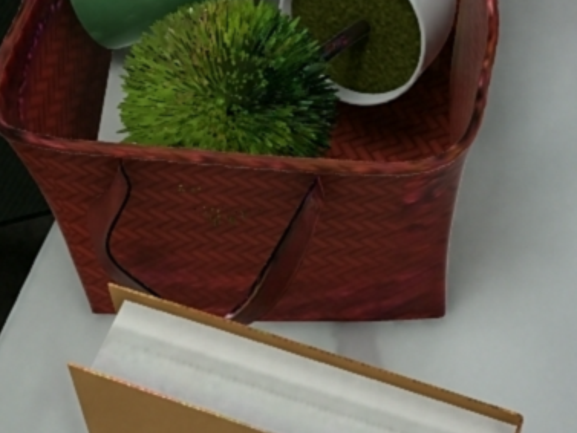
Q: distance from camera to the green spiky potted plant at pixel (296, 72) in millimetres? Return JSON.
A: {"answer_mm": 843}
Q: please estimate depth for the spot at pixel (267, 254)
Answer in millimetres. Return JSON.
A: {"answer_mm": 881}
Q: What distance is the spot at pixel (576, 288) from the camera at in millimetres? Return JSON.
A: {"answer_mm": 943}
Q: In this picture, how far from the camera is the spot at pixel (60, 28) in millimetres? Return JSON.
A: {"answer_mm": 897}
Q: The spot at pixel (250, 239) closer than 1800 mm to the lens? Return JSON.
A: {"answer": true}
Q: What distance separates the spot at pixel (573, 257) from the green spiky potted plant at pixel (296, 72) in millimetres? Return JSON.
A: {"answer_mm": 220}
